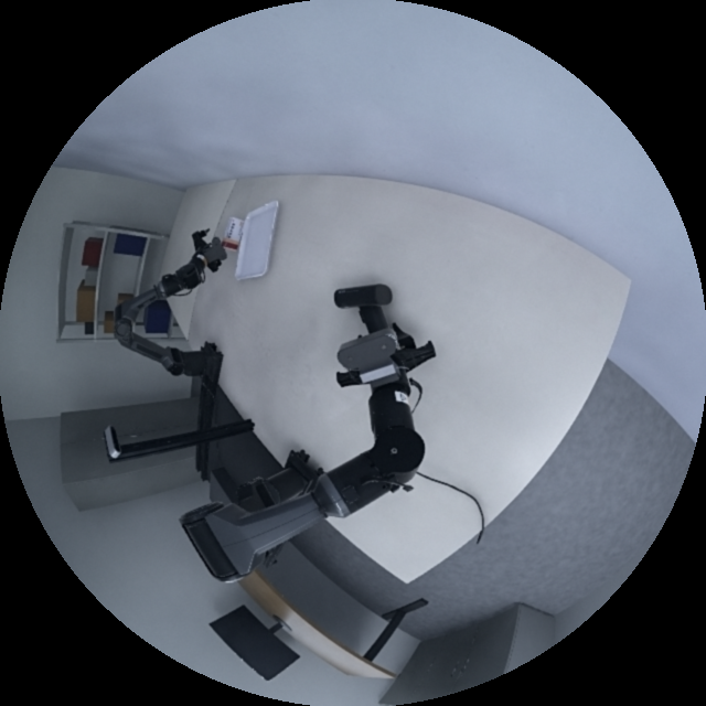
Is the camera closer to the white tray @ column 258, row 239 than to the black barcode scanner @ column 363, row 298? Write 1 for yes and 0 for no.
0

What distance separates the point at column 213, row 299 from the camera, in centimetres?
~90.9 cm.

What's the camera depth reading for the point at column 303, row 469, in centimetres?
~57.4 cm.

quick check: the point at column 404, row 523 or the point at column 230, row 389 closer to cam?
The point at column 404, row 523.

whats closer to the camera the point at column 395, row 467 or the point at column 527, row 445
The point at column 395, row 467.

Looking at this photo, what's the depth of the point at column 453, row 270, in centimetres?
~40.2 cm.

